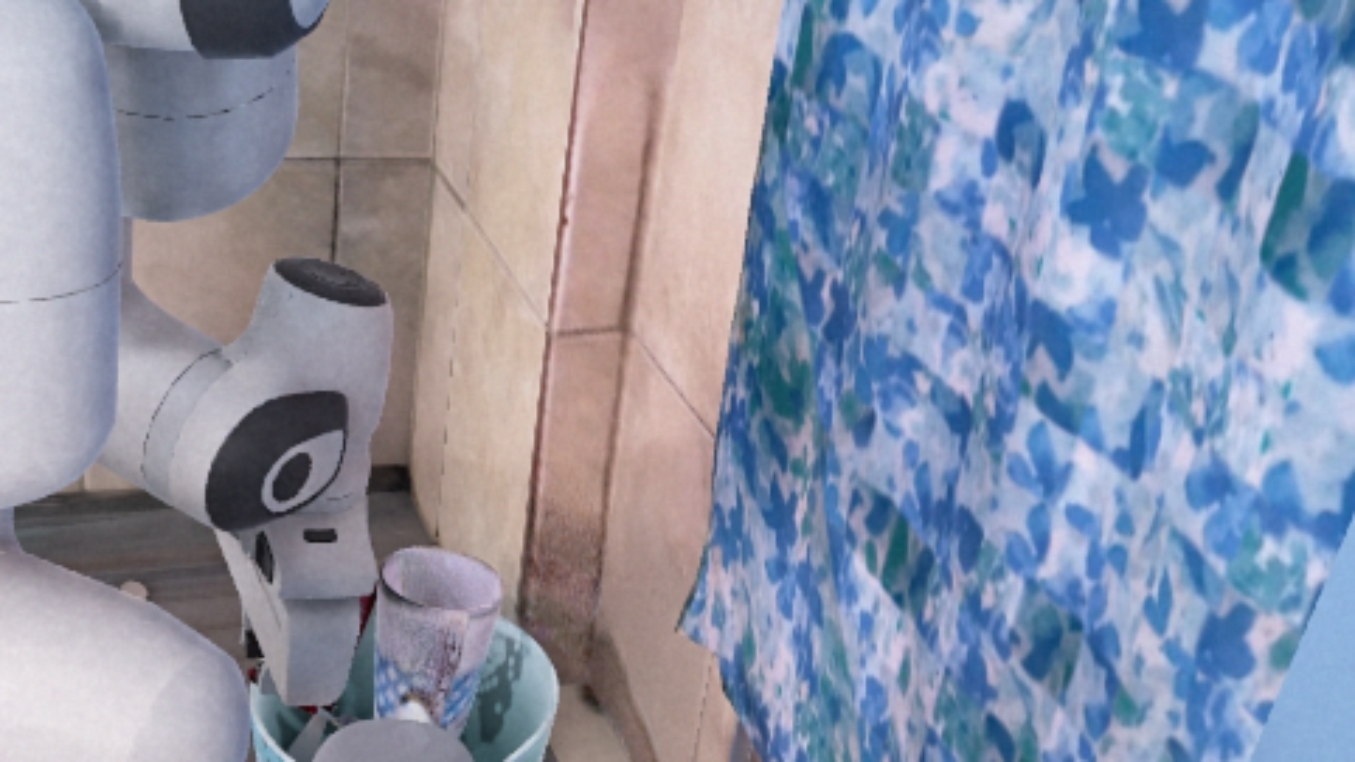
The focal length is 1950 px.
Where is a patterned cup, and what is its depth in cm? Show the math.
Position in the image: (454, 617)
Endpoints: (412, 719), (448, 548)
Size in the image = sqrt((448 - 412)^2 + (719 - 548)^2) = 175 px
True size: about 12.3 cm
Depth = focal length * true size / size in the image = 1950 * 12.3 / 175 = 137.1 cm
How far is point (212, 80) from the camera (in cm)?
87.0
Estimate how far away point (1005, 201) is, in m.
0.811
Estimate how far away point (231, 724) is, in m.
0.814
